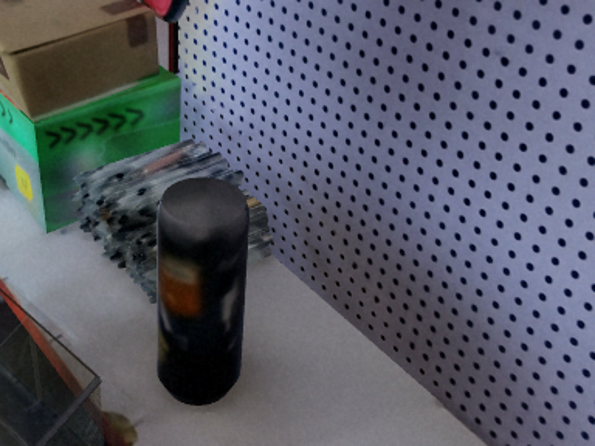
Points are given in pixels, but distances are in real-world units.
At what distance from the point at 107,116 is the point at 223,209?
0.956ft

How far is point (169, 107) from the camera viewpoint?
0.863m

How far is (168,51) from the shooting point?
85.4 cm

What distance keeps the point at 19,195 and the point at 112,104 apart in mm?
152

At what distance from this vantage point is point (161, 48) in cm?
86.0

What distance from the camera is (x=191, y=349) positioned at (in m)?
0.619

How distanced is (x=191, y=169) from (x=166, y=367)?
0.242 m

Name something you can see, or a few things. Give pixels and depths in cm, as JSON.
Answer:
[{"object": "dark cylinder", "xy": [209, 277], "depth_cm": 57.9}]

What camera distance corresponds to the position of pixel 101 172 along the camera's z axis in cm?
80.0

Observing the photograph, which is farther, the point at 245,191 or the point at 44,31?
the point at 245,191

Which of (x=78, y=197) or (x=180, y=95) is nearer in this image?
(x=78, y=197)

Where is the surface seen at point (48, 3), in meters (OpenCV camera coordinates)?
(-0.245, -0.216, 0.802)

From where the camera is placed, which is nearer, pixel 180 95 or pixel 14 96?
pixel 14 96

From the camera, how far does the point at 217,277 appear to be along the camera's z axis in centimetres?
58.1

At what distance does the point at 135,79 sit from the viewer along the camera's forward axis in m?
0.817

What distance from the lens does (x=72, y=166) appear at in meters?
0.807

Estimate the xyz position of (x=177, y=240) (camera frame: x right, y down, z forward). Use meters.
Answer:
(-0.083, 0.012, 0.563)

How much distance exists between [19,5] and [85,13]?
69mm
